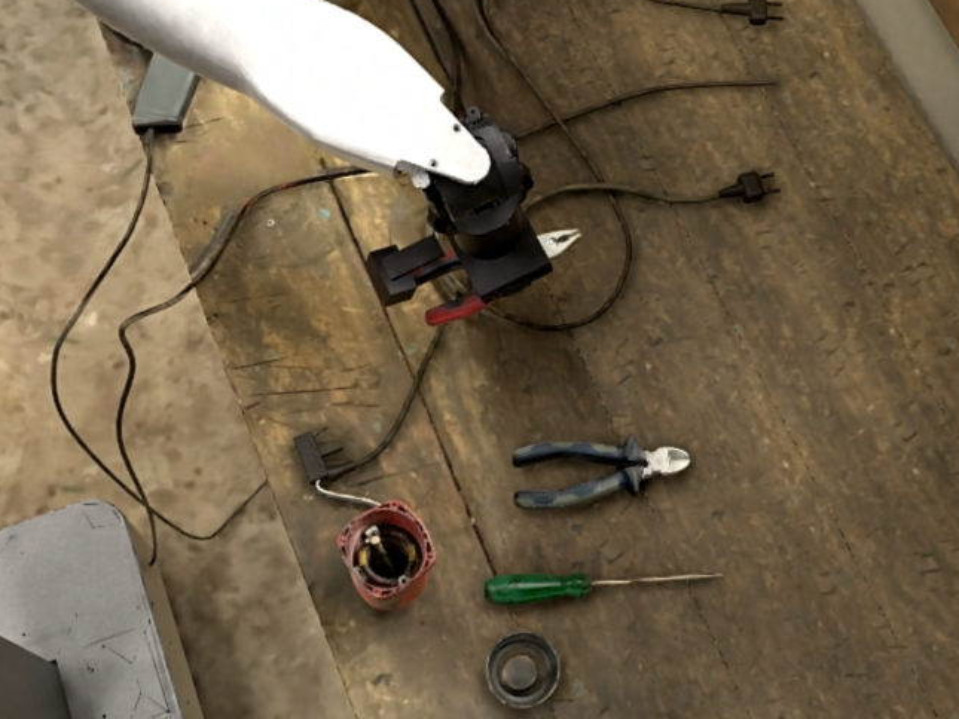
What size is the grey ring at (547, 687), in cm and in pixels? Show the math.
True span ≈ 6.2 cm
Edge pixels: (522, 631), (522, 708)
Span in the image = 708 - 631 = 77 px
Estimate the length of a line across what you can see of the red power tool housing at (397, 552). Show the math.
True span ≈ 6.8 cm
Edge pixels: (351, 576), (429, 537)
Span in the image = sqrt((429 - 351)^2 + (576 - 537)^2) = 87 px
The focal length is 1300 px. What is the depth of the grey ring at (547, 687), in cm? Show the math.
Distance from the camera = focal length * true span / span in the image = 1300 * 6.2 / 77 = 104.7 cm
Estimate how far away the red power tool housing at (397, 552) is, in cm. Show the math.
Distance from the camera = focal length * true span / span in the image = 1300 * 6.8 / 87 = 101.6 cm
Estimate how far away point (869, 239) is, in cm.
132.2
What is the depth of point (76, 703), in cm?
162.9
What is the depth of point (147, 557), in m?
1.81
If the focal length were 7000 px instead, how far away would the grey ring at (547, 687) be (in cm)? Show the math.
Distance from the camera = focal length * true span / span in the image = 7000 * 6.2 / 77 = 563.6 cm
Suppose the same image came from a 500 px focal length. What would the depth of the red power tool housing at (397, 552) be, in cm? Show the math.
Distance from the camera = focal length * true span / span in the image = 500 * 6.8 / 87 = 39.1 cm
